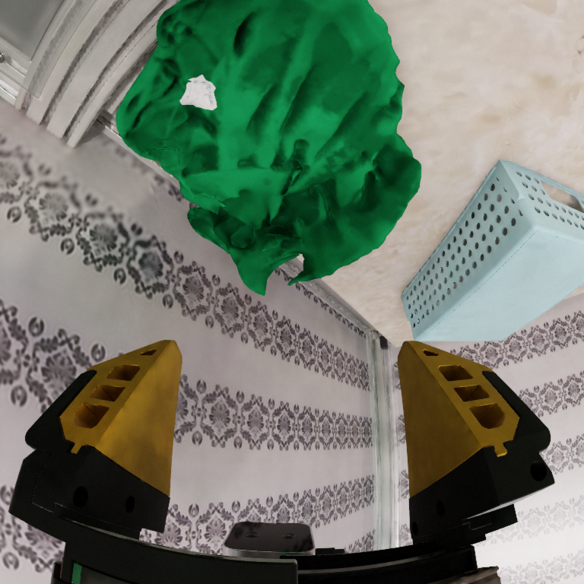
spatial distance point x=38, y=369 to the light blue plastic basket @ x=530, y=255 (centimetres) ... 44.4
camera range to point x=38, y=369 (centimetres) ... 16.8
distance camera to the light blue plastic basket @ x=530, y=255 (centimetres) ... 23.4
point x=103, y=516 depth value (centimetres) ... 5.3
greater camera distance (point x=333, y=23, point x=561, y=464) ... point x=561, y=464
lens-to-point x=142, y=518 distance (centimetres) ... 7.2
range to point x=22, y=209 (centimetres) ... 17.9
